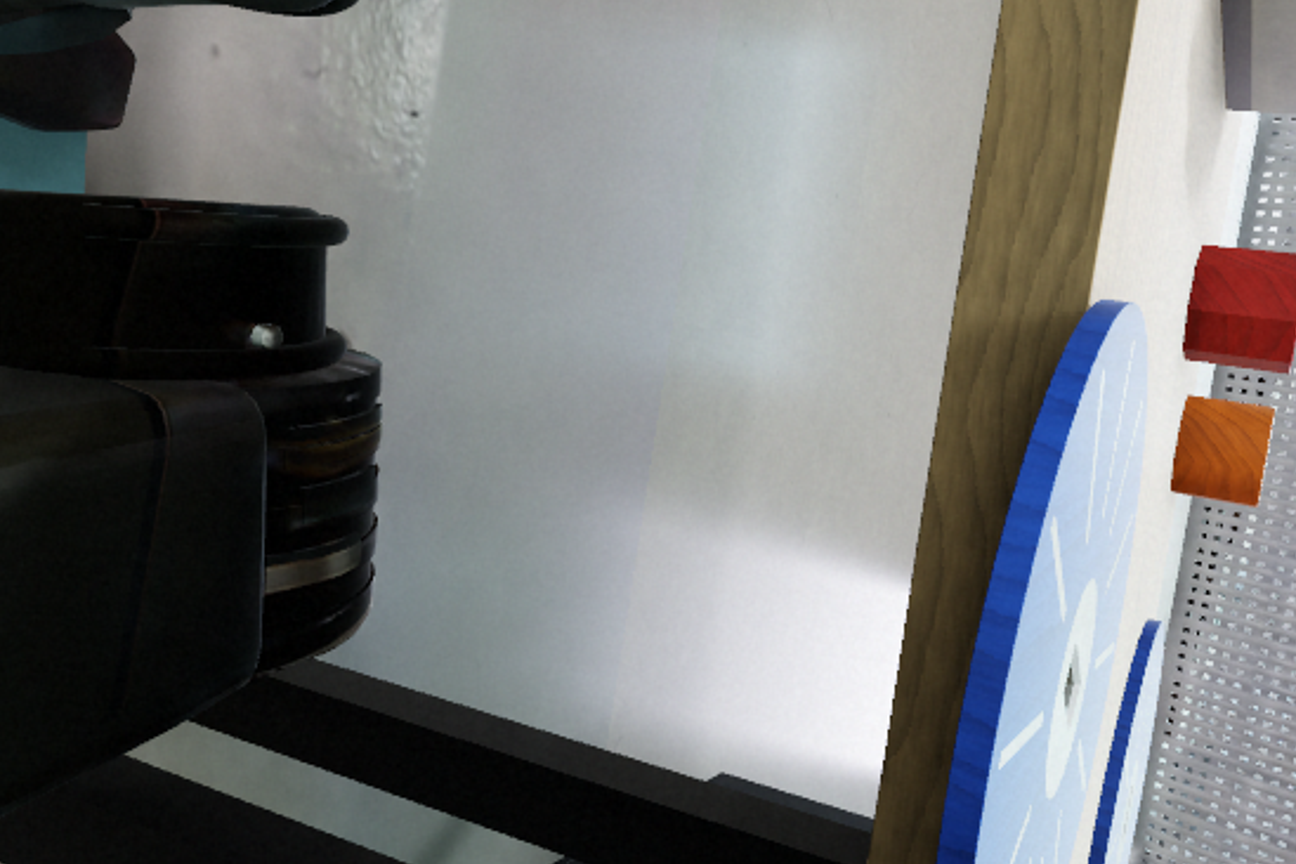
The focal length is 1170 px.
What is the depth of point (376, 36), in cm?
104.0
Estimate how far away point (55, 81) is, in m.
0.719
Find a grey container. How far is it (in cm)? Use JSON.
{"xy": [1264, 829], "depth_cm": 42.4}
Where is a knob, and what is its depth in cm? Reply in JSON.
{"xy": [1261, 293], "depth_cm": 28.6}
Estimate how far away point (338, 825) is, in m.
1.164
